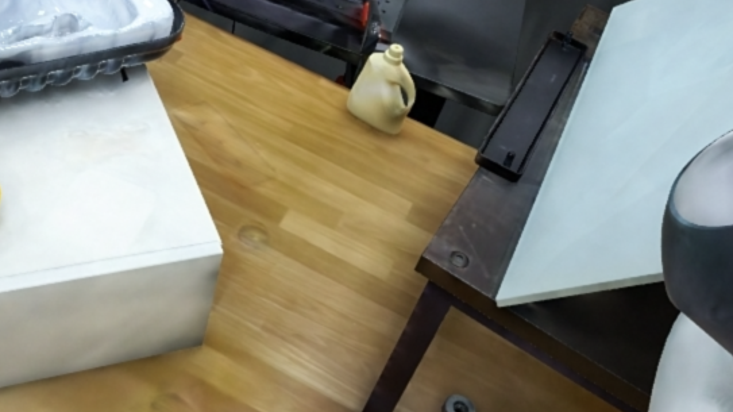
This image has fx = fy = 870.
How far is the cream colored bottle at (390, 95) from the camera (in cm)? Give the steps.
Real size: about 6.2 cm
Edge pixels: (358, 79), (411, 107)
Size in pixels = sqrt((411 - 358)^2 + (107 - 79)^2) = 60 px
Distance = focal length * real size / size in pixels = 870 * 6.2 / 60 = 89.9 cm
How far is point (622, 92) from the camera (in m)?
0.632
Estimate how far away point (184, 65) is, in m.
0.926
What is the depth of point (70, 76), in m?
0.664
